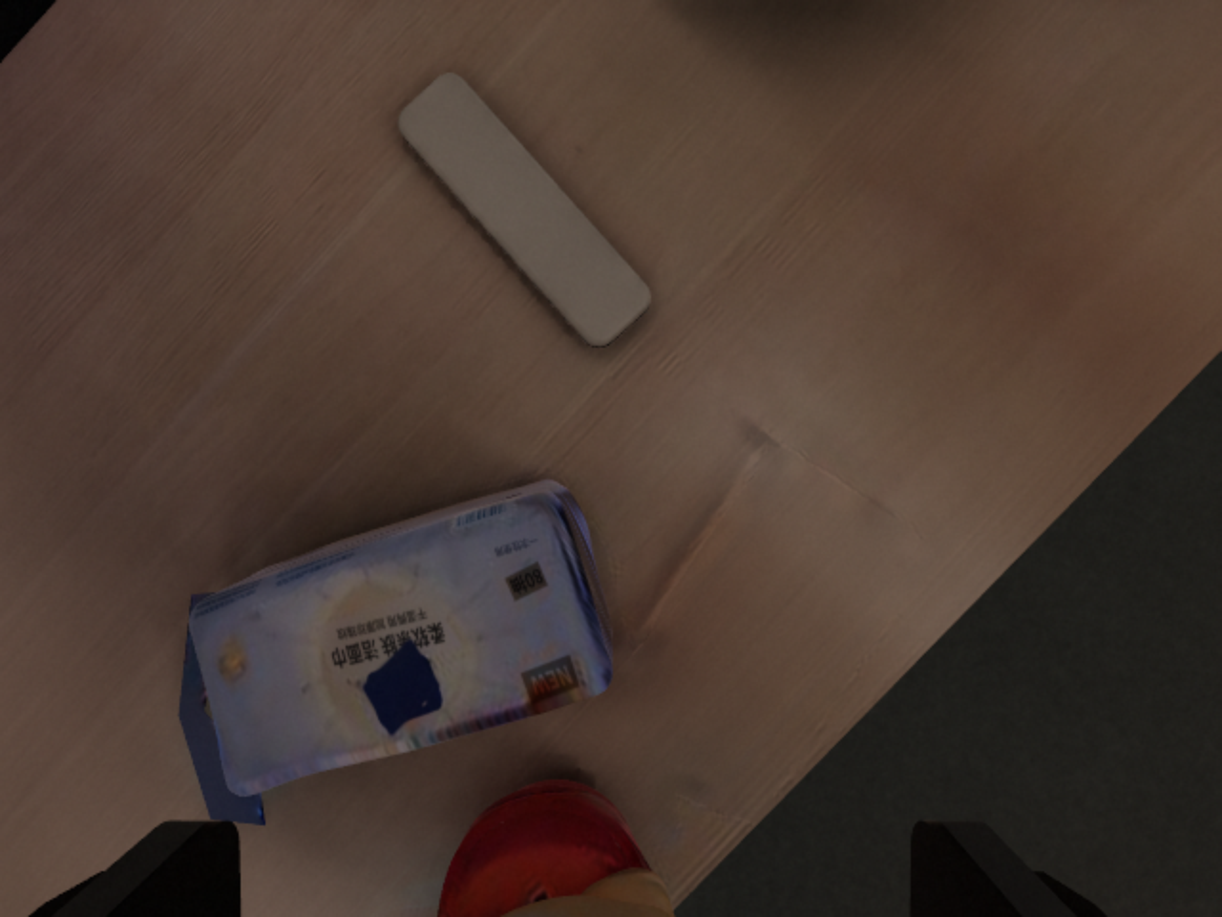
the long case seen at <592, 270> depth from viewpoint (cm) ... 35.4
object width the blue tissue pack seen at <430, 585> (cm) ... 11.2
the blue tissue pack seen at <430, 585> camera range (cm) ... 29.9
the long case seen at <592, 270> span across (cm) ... 4.6
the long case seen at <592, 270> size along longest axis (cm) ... 17.1
